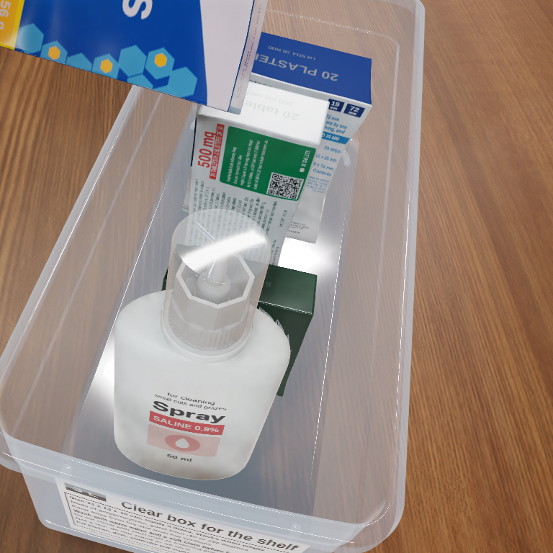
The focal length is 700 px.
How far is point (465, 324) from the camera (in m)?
0.377
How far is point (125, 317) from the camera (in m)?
0.235
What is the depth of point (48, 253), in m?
0.371
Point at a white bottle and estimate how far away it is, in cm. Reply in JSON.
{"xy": [167, 435], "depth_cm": 26.8}
